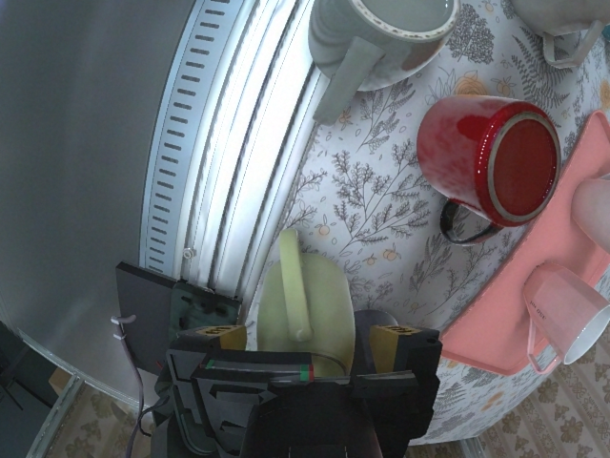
Q1. From the camera's point of view, how much farther is the red mug at (522,149) than the spot at pixel (216,399)? Give it in meters. Number only.
A1. 0.026

Q2. The spot at pixel (226,264) nearer to the lens than the spot at pixel (375,146)? (yes/no)
A2. no

Q3. What distance is there between the coral pink mug at (578,322) and the spot at pixel (375,146)? Give it in meters. Number only.
A3. 0.269

Q4. What's the length of the vector from the spot at pixel (326,328) to the red mug at (522,149)? Give it in meters. Number only.
A4. 0.168

